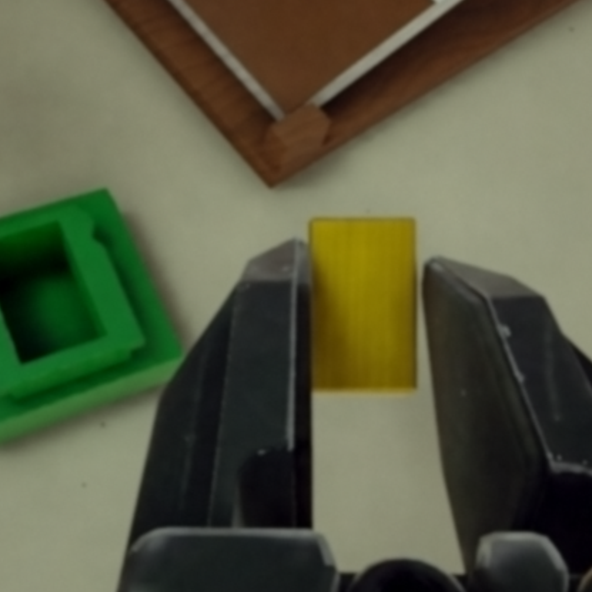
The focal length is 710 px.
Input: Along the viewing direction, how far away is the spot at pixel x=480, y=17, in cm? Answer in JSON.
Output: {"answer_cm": 21.8}
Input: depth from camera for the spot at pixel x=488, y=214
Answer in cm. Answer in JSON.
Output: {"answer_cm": 19.6}
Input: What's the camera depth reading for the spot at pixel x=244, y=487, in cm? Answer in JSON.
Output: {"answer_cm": 5.9}
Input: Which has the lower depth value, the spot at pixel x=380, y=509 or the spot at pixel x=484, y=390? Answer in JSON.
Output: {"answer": "spot at pixel x=484, y=390"}
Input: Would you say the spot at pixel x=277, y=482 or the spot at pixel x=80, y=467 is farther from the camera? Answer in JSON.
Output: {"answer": "spot at pixel x=80, y=467"}
